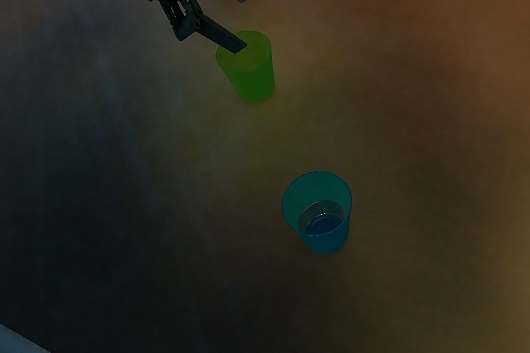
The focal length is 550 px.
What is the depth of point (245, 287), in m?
0.630
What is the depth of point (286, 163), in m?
0.723
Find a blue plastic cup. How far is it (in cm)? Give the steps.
Location: (311, 218)
Opposite edges: (295, 179), (347, 238)
Size in pixels = √((347 - 295)² + (238 - 179)²) = 79 px
True size ≈ 9.1 cm
Depth = focal length × true size / size in pixels = 550 × 9.1 / 79 = 63.4 cm
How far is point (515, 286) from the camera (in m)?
0.596
